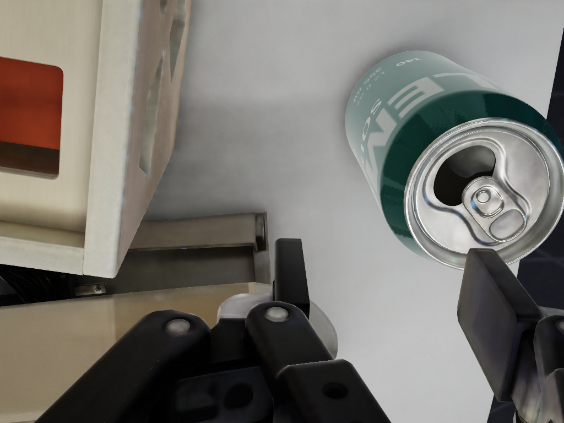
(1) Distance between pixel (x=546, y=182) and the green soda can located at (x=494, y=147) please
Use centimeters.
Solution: 2.2 centimeters
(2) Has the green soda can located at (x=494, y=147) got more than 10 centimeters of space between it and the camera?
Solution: yes
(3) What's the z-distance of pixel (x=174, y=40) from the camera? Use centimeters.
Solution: 27.9 centimeters
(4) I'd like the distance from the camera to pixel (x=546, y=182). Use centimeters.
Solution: 21.4 centimeters
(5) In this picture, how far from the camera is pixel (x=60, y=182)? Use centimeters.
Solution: 19.6 centimeters
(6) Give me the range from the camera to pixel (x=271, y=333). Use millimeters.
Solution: 115 millimeters
